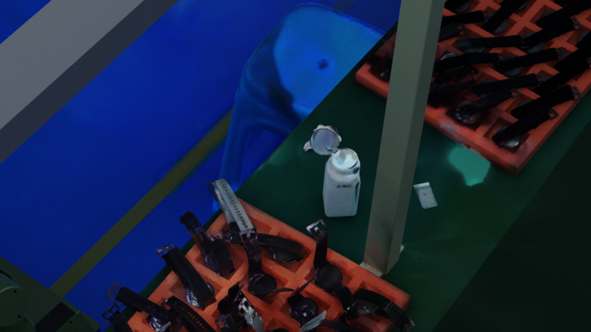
The scene depth at the white plastic bottle at pixel (346,166) is 235 centimeters.
Looking at pixel (169,288) and pixel (148,173), what sits nearer the lens is pixel (169,288).
From the viewpoint of this photo, the black watch at pixel (120,323) is 223 centimeters away.
